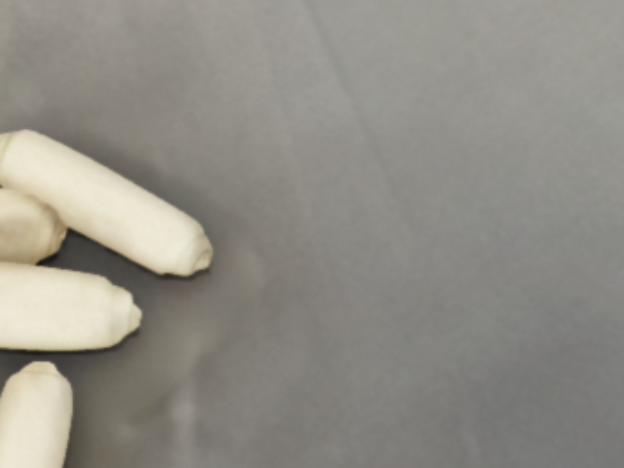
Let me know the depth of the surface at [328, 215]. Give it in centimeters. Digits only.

119

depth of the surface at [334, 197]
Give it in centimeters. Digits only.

119

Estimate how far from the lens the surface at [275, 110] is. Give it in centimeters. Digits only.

121

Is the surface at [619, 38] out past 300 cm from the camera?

Nope

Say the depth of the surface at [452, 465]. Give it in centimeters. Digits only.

116

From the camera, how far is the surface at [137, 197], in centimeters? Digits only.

116

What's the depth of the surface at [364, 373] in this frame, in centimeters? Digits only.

117

